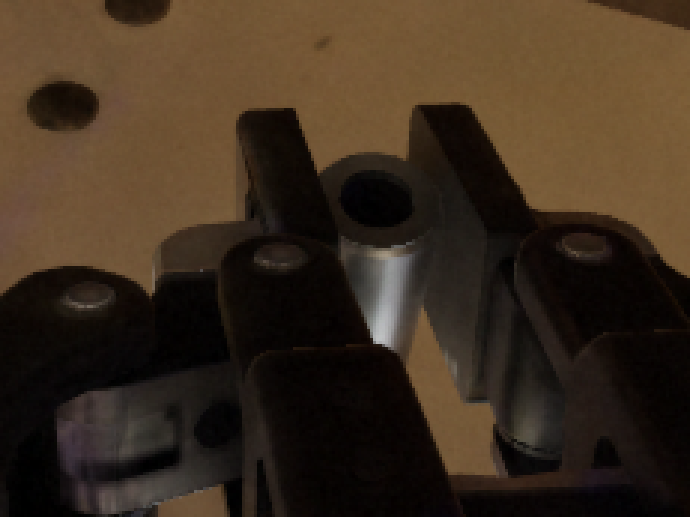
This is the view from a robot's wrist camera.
Along the camera's viewing axis, the surface at 168,473 is 5.0 inches out.
The camera sees the surface at 345,392 at a depth of 4.0 inches.
Between the surface at 252,264 and the surface at 291,40, the lens is nearest to the surface at 252,264.
The actual distance between the surface at 345,392 and the surface at 168,473 is close to 1.2 inches.
The picture puts the surface at 548,240 at a depth of 5.3 inches.
Measured in 3D, the distance from the surface at 404,55 to the surface at 291,40 is 1.4 inches.
